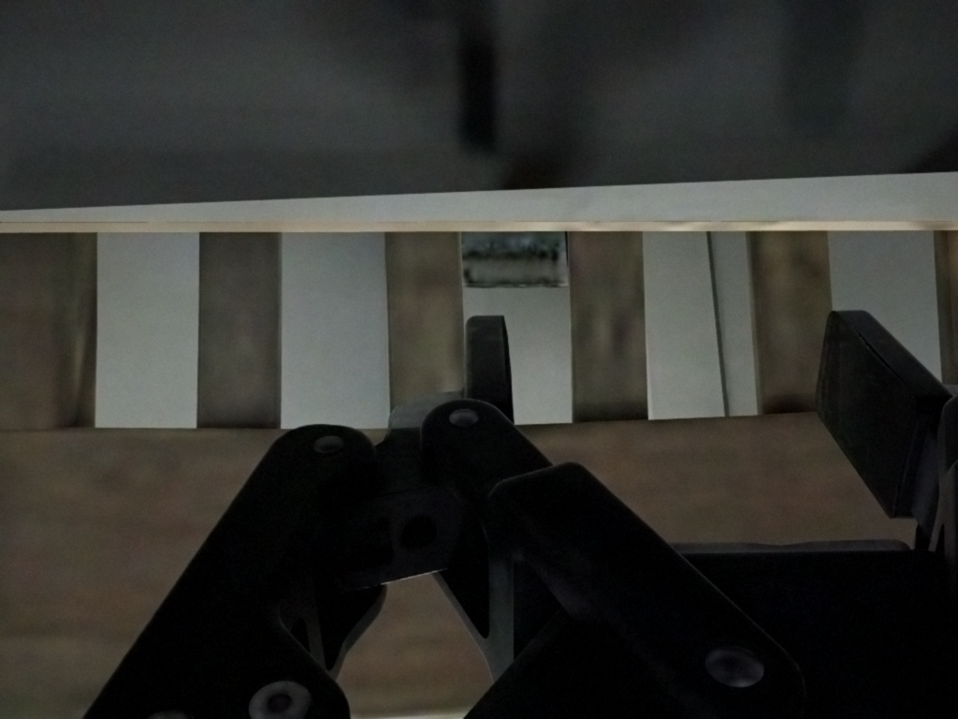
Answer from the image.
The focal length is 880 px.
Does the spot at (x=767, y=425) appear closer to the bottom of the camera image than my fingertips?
Yes.
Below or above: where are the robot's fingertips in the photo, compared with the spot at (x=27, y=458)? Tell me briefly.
In the photo, the robot's fingertips are above the spot at (x=27, y=458).
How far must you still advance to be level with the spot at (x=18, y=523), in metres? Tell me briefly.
I'd say 0.072 meters.
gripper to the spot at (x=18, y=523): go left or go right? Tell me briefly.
It's left for the spot at (x=18, y=523).
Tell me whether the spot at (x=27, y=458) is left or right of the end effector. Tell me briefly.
Left.
